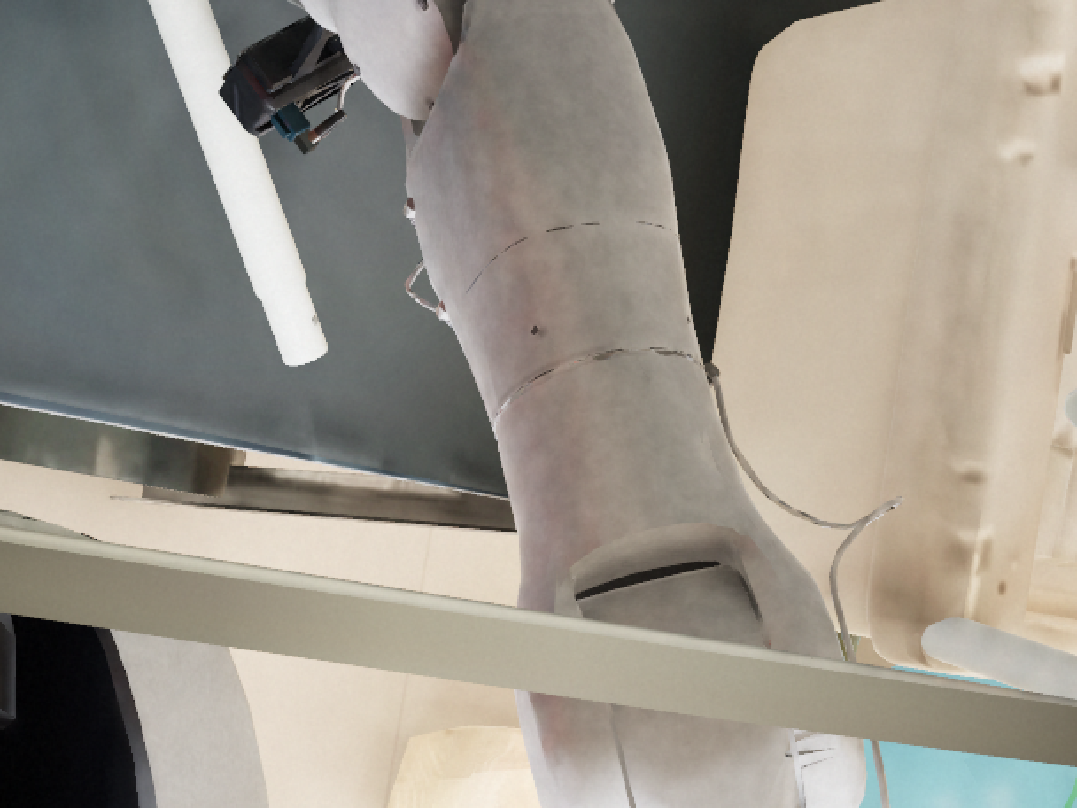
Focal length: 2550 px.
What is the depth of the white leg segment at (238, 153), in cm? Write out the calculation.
Actual span ≈ 2.7 cm
Endpoints: (208, 164), (260, 146)
Span in pixels = √((260 - 208)² + (164 - 146)²) = 55 px
Distance = focal length · actual span / span in pixels = 2550 · 2.7 / 55 = 125.2 cm
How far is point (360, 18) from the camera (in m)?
1.014
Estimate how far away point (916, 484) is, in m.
1.442
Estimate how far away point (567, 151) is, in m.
0.938
